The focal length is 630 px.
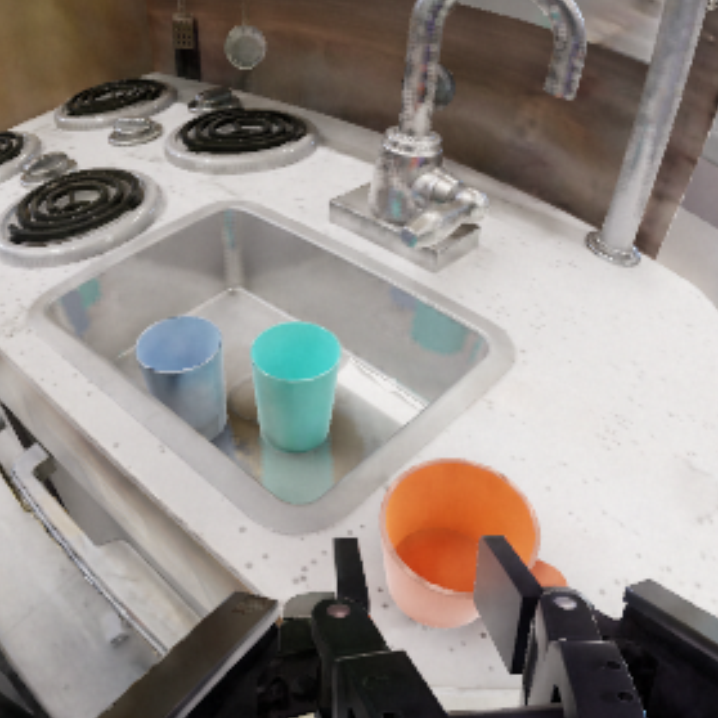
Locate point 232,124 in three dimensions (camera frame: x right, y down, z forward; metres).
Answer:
(-0.110, -0.222, 0.553)

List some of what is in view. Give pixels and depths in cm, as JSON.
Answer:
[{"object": "faucet", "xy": [415, 122], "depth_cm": 36.9}]

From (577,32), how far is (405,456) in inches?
10.18

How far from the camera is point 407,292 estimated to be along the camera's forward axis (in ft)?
1.246

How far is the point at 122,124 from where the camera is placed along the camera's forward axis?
55.0 cm

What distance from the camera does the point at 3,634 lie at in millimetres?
723

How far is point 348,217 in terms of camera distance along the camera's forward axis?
16.67 inches

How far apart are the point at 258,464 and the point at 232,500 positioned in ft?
0.320

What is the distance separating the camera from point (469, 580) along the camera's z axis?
0.771 ft

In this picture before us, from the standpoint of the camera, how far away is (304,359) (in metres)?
0.370

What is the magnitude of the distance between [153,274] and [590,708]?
40.1 centimetres

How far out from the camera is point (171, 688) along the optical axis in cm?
8.1

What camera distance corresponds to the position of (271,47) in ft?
1.951

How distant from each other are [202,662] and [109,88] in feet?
2.293

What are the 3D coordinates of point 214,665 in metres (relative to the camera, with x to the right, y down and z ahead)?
(-0.023, 0.048, 0.088)
